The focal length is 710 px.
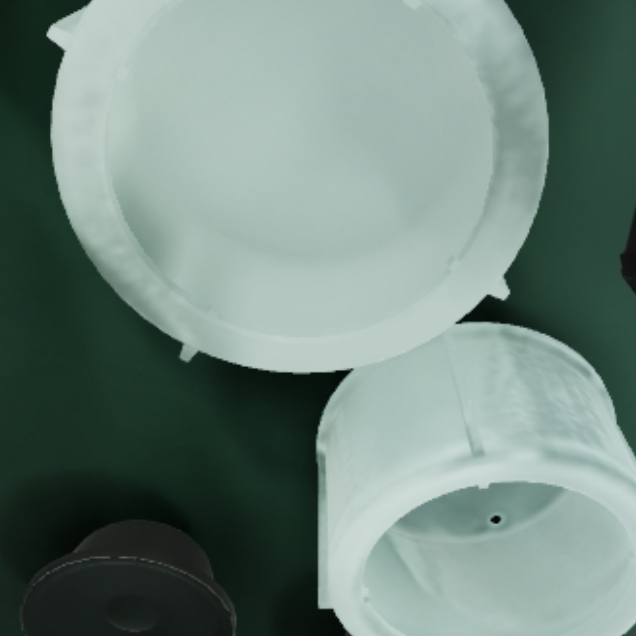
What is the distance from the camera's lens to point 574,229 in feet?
0.457

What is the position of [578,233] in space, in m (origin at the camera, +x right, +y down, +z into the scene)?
(0.052, -0.017, 0.140)

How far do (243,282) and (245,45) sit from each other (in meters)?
0.039

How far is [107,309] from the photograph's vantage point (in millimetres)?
150

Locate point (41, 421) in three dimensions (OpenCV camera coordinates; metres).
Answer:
(-0.064, 0.024, 0.166)

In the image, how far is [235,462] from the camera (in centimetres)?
17.3

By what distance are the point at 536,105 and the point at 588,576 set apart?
10.9 cm

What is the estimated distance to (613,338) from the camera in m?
0.153

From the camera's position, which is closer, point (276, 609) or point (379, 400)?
point (379, 400)

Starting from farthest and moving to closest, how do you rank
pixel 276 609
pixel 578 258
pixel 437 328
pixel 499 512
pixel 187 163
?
pixel 276 609, pixel 499 512, pixel 578 258, pixel 187 163, pixel 437 328

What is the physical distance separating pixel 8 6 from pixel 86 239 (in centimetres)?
5.3

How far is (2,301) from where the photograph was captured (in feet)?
0.488

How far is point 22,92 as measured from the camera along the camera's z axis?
0.411ft

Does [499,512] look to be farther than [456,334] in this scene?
Yes

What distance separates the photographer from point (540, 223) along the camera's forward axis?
0.455 ft

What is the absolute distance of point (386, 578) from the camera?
0.159m

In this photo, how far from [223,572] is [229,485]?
0.033m
